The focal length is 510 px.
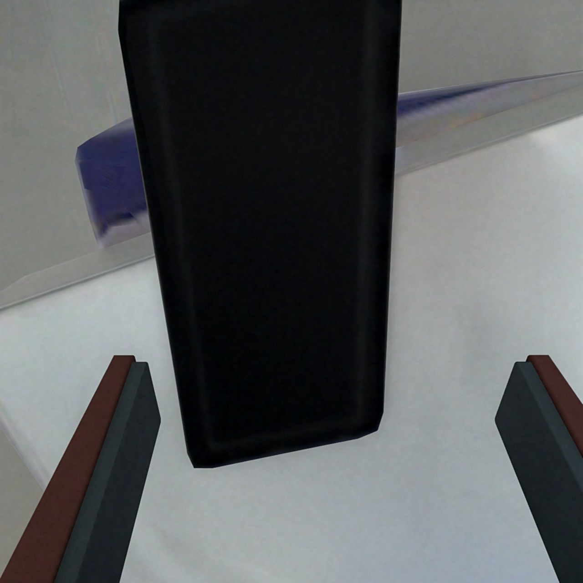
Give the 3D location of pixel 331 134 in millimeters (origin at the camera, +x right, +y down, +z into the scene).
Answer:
(10, -40, 129)

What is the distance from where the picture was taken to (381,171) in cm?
13.2

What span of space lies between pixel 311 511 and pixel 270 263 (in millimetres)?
99

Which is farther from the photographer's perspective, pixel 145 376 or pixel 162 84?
pixel 162 84

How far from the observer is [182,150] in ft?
0.429

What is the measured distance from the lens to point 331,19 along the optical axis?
0.120 meters

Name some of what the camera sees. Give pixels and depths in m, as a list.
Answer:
- black phone [293, 192]: 0.134 m

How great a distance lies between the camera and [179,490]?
0.597ft

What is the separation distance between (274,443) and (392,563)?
0.077 meters

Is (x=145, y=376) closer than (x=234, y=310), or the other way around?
(x=145, y=376)

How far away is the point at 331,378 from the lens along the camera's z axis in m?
0.153

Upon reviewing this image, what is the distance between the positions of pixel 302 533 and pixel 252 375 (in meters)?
0.075

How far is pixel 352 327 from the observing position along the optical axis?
148 millimetres

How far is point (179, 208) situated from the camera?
13.6cm

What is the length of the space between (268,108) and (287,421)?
92 millimetres

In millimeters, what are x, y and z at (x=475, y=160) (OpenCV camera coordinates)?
(51, -36, 141)

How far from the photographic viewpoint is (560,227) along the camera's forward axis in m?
0.147

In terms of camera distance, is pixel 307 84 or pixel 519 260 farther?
pixel 519 260
